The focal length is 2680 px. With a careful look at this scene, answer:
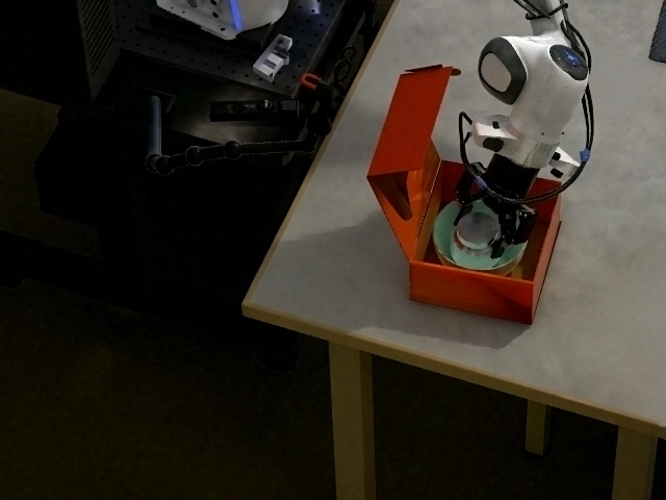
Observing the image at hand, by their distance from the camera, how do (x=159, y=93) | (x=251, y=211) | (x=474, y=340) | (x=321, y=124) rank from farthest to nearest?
(x=251, y=211), (x=159, y=93), (x=474, y=340), (x=321, y=124)

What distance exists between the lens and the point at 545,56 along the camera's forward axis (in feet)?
13.268

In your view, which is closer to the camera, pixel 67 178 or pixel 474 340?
pixel 474 340

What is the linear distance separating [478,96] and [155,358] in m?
0.965

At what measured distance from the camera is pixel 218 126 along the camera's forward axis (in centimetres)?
445.3

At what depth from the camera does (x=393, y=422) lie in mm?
4994

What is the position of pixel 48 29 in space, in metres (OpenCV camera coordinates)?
(-0.463, -0.358, 4.367)

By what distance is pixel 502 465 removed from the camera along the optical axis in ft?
16.171

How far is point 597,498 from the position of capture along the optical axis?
4879 millimetres

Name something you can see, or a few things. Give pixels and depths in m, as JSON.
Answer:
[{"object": "silver lid", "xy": [476, 226], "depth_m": 4.196}]

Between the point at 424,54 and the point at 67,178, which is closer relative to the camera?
the point at 424,54

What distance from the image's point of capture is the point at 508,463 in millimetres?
4931

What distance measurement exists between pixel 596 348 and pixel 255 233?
980 mm

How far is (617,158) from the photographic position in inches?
172.79

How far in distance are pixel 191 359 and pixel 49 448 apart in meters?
0.324

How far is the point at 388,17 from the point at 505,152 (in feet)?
1.908

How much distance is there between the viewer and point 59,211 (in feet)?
16.866

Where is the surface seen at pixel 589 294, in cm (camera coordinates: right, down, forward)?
(40.3, 7.0, 422.2)
